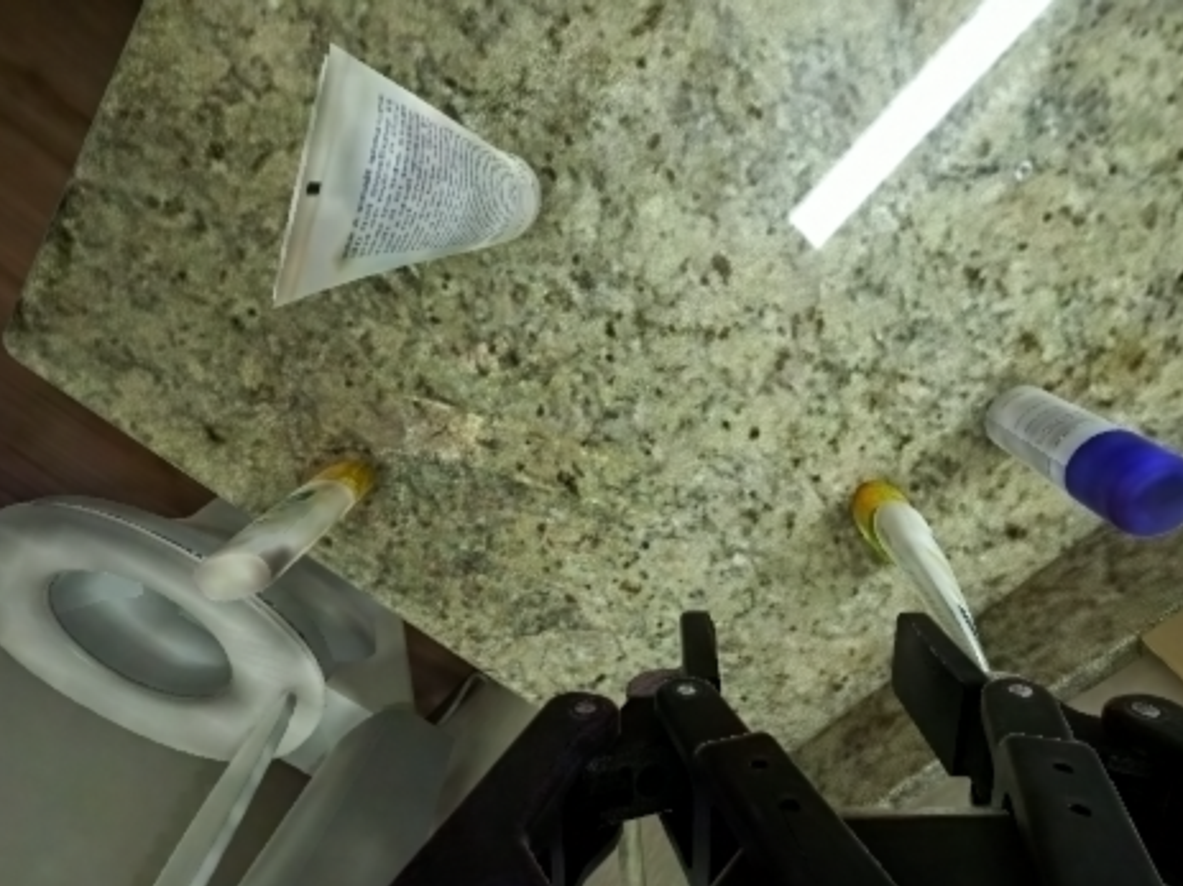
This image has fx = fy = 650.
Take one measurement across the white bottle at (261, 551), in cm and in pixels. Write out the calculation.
Actual size ≈ 8.9 cm
Edge pixels: (204, 597), (348, 485)
Size in the image = √((348 - 204)² + (597 - 485)²) = 182 px
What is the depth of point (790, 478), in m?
0.386
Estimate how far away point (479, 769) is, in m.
1.050
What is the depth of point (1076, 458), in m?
0.283
